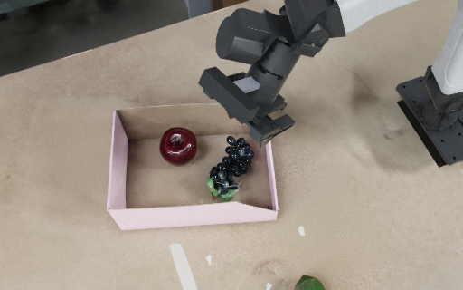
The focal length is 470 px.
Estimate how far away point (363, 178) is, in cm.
98.0
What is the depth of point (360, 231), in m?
0.926
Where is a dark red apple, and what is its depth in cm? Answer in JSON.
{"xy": [184, 150], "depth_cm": 92.7}
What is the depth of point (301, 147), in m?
1.018
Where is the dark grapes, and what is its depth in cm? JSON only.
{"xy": [224, 170], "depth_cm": 93.6}
